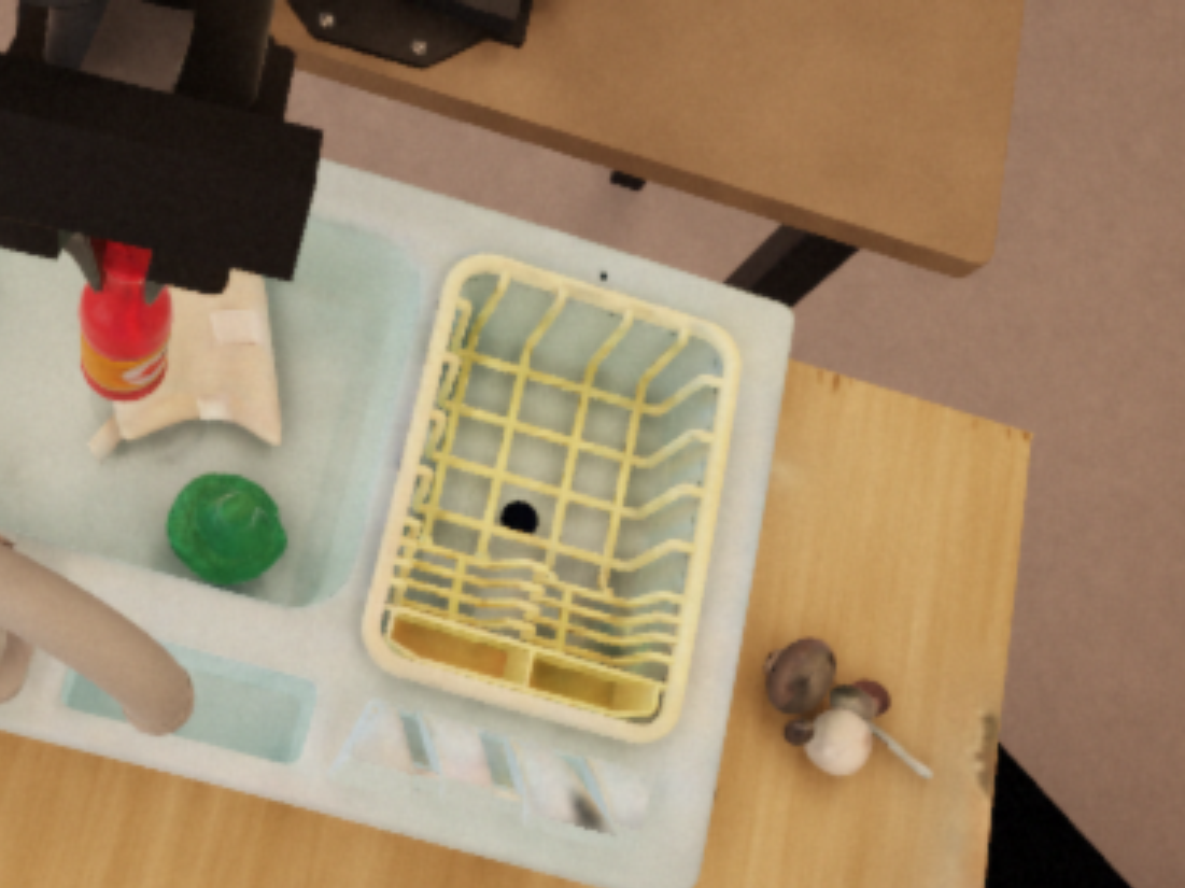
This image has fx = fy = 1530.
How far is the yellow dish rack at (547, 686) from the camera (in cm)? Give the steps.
True size ≈ 18.5 cm
Edge pixels: (510, 710), (612, 291)
Size in pixels = √((612 - 510)² + (710 - 291)²) = 431 px
Depth = focal length · true size / size in pixels = 1530 · 18.5 / 431 = 65.7 cm
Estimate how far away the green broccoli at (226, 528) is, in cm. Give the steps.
True size ≈ 4.9 cm
Edge pixels: (184, 486), (267, 569)
Size in pixels = √((267 - 184)² + (569 - 486)²) = 117 px
Depth = focal length · true size / size in pixels = 1530 · 4.9 / 117 = 64.1 cm
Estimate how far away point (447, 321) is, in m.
0.634
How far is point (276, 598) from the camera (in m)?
0.655
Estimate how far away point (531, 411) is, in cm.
69.6
